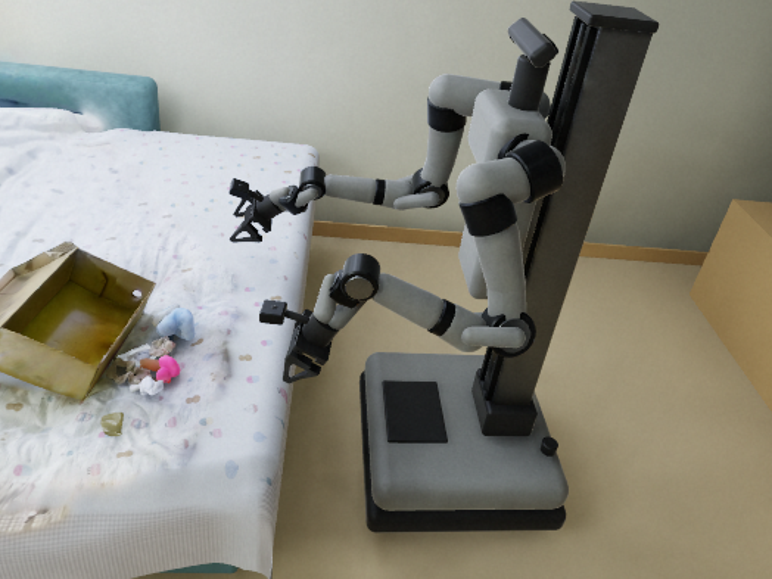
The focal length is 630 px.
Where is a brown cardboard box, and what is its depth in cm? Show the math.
Pixel: (69, 327)
Edges: (13, 377), (76, 246)
Size in the image = sqrt((76 - 13)^2 + (377 - 246)^2) = 145 px
Real size ≈ 30.4 cm
Depth = focal length * real size / size in the image = 630 * 30.4 / 145 = 132.1 cm
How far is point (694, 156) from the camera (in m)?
2.526
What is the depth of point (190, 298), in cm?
148.1
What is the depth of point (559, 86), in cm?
121.8
